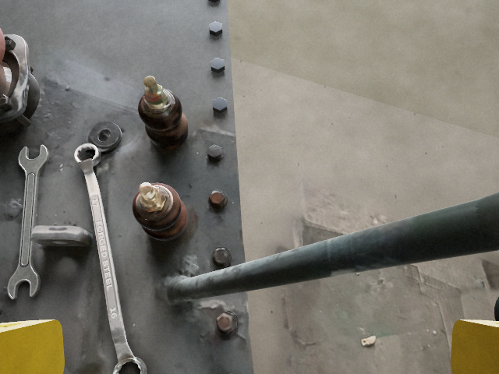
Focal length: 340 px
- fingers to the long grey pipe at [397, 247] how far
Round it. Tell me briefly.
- My estimate: 4 in.
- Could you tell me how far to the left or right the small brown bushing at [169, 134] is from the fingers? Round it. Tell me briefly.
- Approximately 4 in left.
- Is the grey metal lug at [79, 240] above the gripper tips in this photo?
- Yes.
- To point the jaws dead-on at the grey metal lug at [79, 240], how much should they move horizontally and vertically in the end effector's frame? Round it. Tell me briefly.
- Shift 7 in left and 2 in down.
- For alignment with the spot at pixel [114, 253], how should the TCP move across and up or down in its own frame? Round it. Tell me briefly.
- The gripper should go 6 in left and 3 in down.
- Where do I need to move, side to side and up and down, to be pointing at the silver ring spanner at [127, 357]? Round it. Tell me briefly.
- Translate 5 in left and 6 in down.
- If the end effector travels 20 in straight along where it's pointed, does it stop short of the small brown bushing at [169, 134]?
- No.
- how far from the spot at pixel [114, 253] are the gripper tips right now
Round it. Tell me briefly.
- It measures 13 in.
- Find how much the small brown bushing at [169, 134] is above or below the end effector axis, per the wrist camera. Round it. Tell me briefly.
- Target offset 2 in up.
